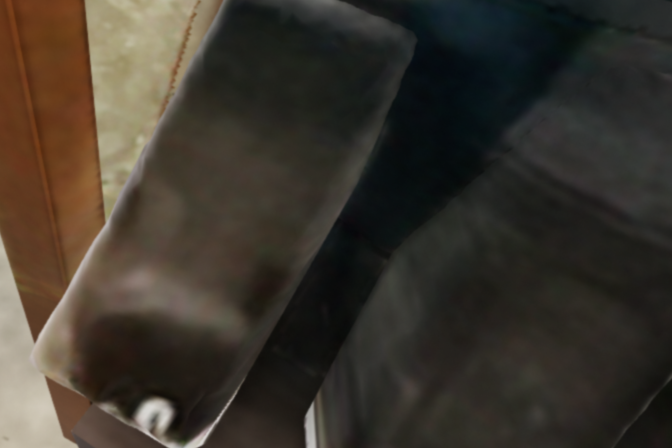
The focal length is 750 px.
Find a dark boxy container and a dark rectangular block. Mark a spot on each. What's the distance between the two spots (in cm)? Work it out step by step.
Dark boxy container: at (492, 393), depth ≈ 24.7 cm
Dark rectangular block: at (170, 364), depth ≈ 23.7 cm
Offset across the image ≈ 10.5 cm
Depth offset = 24.7 - 23.7 = 1.0 cm
Distance = sqrt(offset across the image^2 + depth offset^2) = sqrt(10.5^2 + 1.0^2) = 10.5 cm
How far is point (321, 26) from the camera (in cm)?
20.9
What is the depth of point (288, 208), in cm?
23.0
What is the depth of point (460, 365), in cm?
25.1
